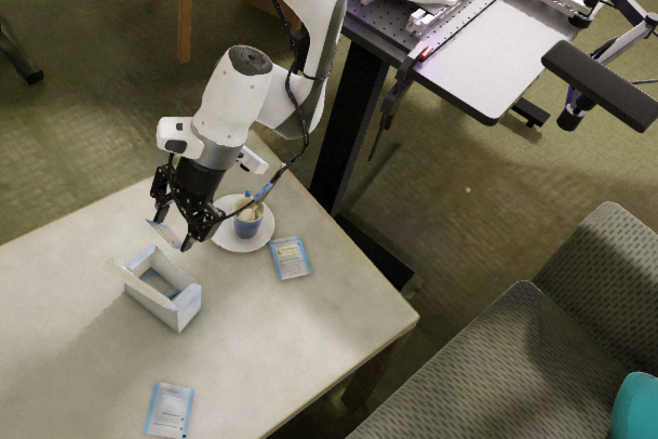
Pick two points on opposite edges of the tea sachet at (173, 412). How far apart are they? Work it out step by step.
True size ≈ 6.8 cm
Edge pixels: (149, 407), (190, 416)
Apparent size = sqrt((190 - 149)^2 + (416 - 407)^2) = 42 px
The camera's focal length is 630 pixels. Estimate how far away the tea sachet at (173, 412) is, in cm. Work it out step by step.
Distance from the camera = focal length * true size / apparent size = 630 * 6.8 / 42 = 102.0 cm
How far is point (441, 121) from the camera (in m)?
2.25
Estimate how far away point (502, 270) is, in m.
1.86
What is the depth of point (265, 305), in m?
1.18
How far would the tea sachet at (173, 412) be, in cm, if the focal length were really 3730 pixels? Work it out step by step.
Distance from the camera = focal length * true size / apparent size = 3730 * 6.8 / 42 = 603.9 cm
